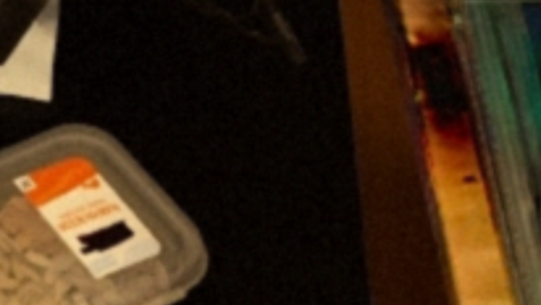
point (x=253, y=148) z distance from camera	7.5 ft
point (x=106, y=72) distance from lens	7.6 ft
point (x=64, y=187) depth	7.0 ft
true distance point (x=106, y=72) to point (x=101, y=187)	0.6 ft
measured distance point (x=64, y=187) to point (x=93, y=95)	0.5 ft
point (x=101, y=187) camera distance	7.1 ft
